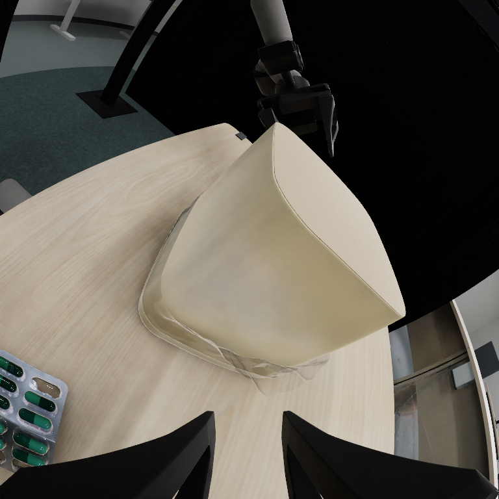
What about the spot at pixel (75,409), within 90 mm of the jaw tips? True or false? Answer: False.
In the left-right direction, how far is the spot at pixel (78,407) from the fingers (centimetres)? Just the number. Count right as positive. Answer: -11.0
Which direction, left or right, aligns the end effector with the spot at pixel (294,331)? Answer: right
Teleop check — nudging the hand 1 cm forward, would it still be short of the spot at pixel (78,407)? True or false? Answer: True.
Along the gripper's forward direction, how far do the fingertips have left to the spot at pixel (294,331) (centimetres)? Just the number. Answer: 7.1
